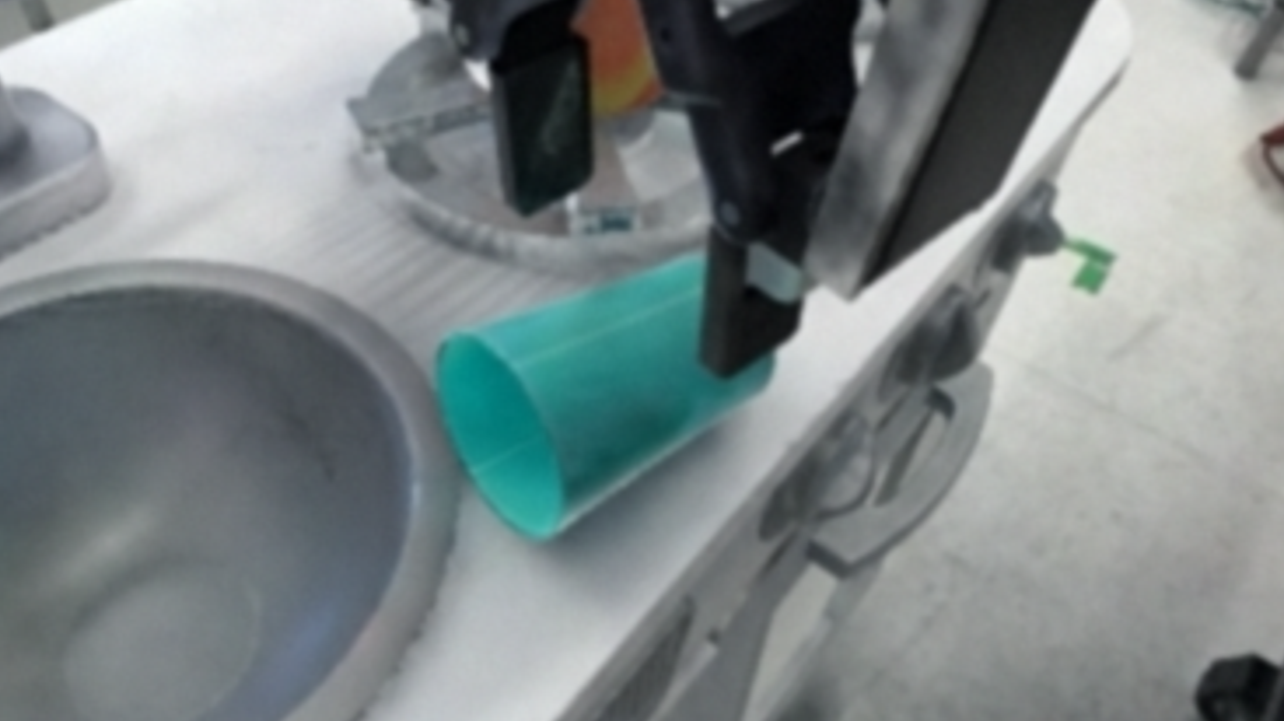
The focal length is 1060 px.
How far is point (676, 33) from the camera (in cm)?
14.9
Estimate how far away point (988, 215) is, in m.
0.329
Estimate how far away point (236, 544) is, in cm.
30.4
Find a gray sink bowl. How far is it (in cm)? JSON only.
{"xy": [22, 519], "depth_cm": 29.1}
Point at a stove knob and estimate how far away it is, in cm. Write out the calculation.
Location: (848, 453)
Endpoints: (804, 524), (870, 425)
Size in the image = sqrt((870 - 804)^2 + (524 - 425)^2) = 119 px
Actual size ≈ 3.6 cm
Depth = focal length * actual size / size in the image = 1060 * 3.6 / 119 = 32.1 cm
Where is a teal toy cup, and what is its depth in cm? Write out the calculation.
Location: (582, 369)
Endpoints: (547, 304), (654, 461)
Size in the image = sqrt((654 - 547)^2 + (461 - 304)^2) = 190 px
Actual size ≈ 4.2 cm
Depth = focal length * actual size / size in the image = 1060 * 4.2 / 190 = 23.4 cm
